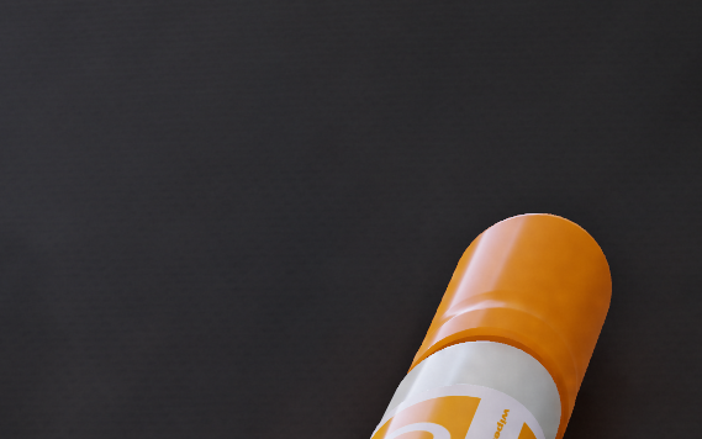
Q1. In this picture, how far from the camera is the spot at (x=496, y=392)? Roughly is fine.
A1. 33 centimeters

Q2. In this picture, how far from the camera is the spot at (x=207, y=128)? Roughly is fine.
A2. 41 centimeters

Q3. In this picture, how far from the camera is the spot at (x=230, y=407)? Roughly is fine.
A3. 36 centimeters

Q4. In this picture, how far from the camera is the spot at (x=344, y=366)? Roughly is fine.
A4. 36 centimeters

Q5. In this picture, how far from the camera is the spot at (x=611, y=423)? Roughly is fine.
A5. 35 centimeters

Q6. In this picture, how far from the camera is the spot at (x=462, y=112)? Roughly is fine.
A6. 40 centimeters

